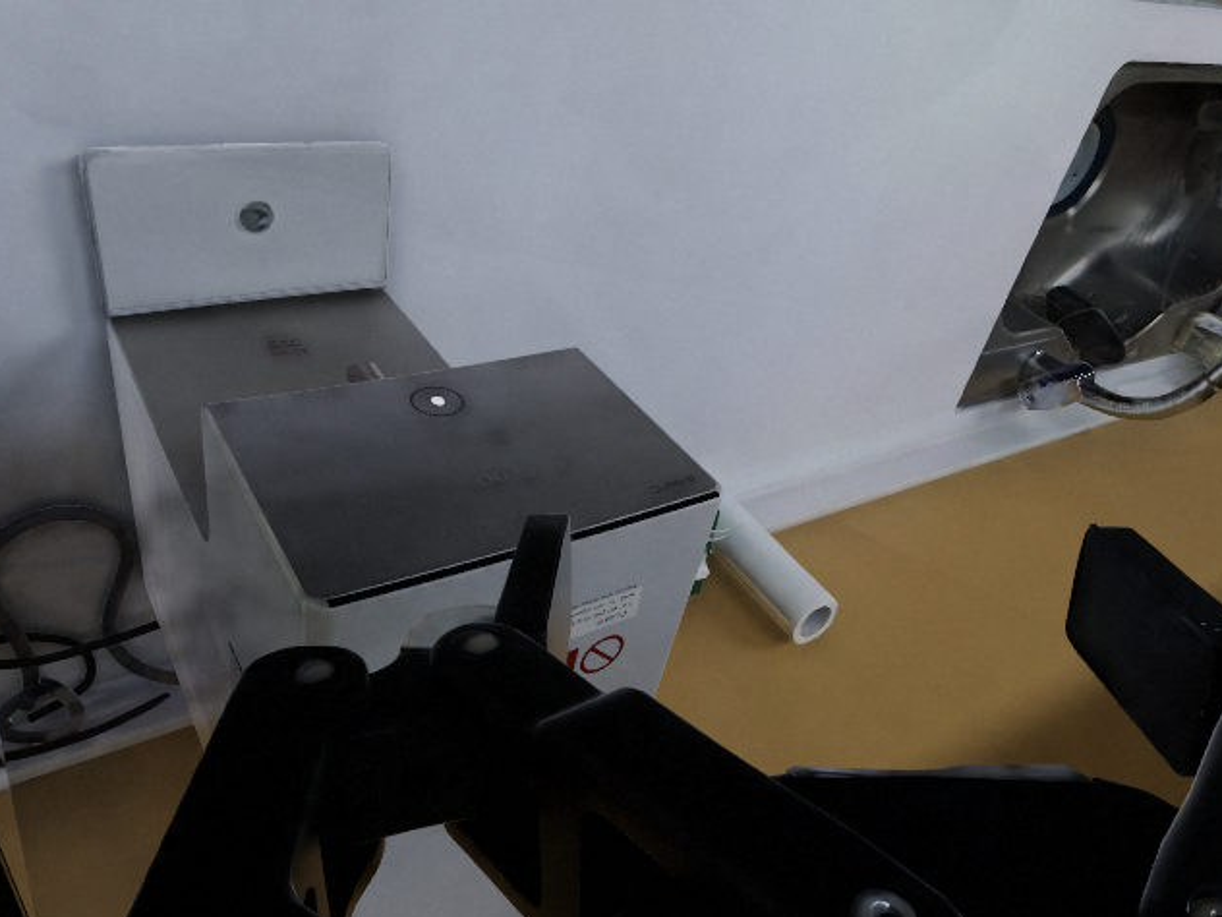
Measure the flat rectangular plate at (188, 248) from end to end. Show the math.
Physical size: about 17.5 cm
Opposite edges: (96, 231), (388, 215)
Apparent size = sqrt((388 - 96)^2 + (231 - 215)^2) = 292 px
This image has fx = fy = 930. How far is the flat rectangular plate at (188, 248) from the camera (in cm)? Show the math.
Depth = focal length * physical size / apparent size = 930 * 17.5 / 292 = 55.7 cm
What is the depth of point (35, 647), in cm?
70.4
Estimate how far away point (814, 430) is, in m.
1.147
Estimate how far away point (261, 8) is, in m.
0.540
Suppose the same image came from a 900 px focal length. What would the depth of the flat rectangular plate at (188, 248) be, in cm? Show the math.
Depth = focal length * physical size / apparent size = 900 * 17.5 / 292 = 53.9 cm
